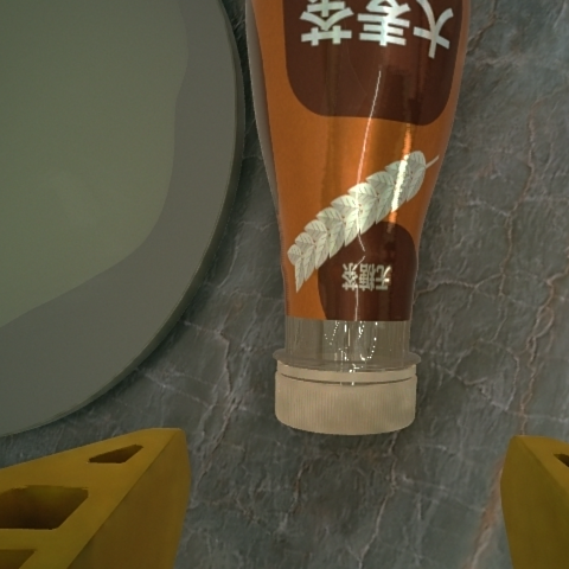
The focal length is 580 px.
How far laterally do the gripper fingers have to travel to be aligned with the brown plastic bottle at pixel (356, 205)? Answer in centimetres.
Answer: right 0.2
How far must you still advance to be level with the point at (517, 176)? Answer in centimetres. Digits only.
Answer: 8.7
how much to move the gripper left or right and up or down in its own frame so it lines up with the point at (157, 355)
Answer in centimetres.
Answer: left 6.4, then down 4.3
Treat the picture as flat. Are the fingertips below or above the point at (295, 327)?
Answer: below
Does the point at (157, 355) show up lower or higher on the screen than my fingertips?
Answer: higher
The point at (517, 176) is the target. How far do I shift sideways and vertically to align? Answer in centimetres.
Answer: right 4.9, then up 1.7
